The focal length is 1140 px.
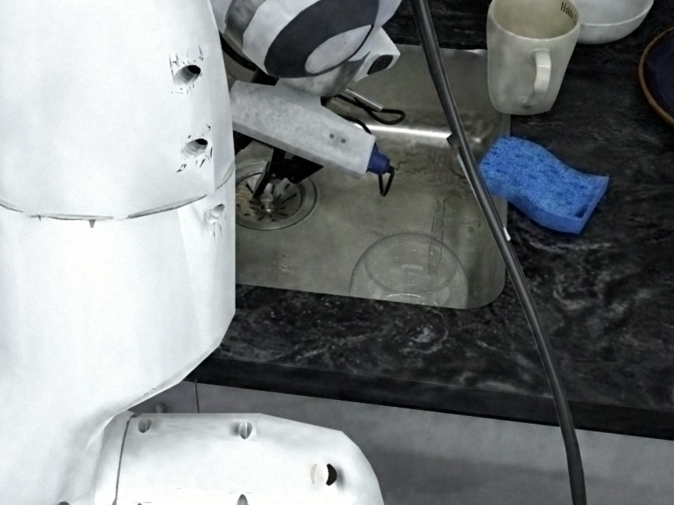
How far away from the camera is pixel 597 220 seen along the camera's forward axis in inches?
43.98

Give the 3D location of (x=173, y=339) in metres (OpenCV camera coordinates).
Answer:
(-0.069, 0.037, 0.482)

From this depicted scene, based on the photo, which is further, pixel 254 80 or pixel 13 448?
pixel 254 80

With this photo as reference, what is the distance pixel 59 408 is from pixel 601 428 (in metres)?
0.645

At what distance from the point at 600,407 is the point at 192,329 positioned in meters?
0.574

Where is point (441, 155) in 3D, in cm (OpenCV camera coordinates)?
(12.6, -11.8, 138.4)

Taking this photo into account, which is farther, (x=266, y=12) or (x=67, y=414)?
(x=266, y=12)

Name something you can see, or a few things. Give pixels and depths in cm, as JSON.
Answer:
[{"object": "blue sponge", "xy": [562, 195], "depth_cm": 110.6}, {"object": "cream mug", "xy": [540, 62], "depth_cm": 111.7}]

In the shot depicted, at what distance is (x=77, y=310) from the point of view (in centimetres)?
46.2

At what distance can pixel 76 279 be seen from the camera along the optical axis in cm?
45.6

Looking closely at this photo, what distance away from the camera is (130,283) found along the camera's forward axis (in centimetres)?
46.0

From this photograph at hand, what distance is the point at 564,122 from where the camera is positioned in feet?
3.979

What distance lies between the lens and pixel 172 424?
22.14 inches

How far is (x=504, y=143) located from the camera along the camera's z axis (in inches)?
45.45

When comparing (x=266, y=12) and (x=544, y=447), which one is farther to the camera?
(x=544, y=447)

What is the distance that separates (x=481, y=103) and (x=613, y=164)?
0.228 meters

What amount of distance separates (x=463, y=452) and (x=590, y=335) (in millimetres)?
162

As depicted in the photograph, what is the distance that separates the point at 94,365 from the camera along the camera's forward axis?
0.474 m
